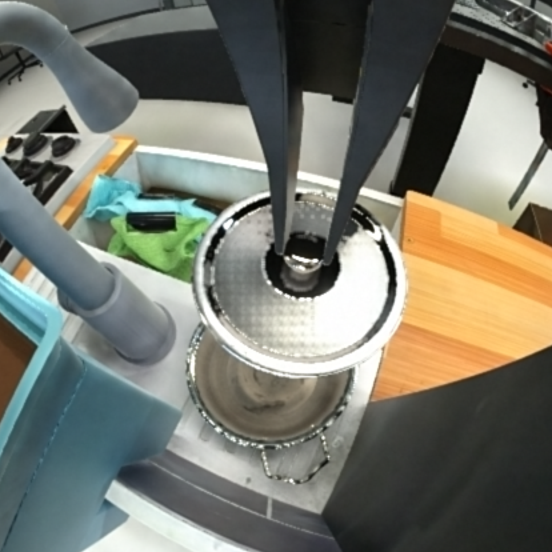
**Question:** Tell me if pixel 416,131 is farther away than pixel 278,307. (Y/N)
**Answer:** Y

**Question:** Need to know if pixel 14,12 is further from the camera than pixel 47,30. (Y/N)
**Answer:** N

**Question:** If you measured straight from pixel 216,540 to pixel 416,131 with a ruler, what would you get in millimeters? Reply in plain English.
**Answer:** About 530 millimetres apart.

**Question:** Please identify which of pixel 363,246 and pixel 52,220 is nearest the camera. Reply in plain English.
**Answer:** Pretty sure it's pixel 52,220.

**Question:** Say the depth of pixel 216,540. (Unit: millimeters) Reply in plain English.
**Answer:** Looks like 69 millimetres.

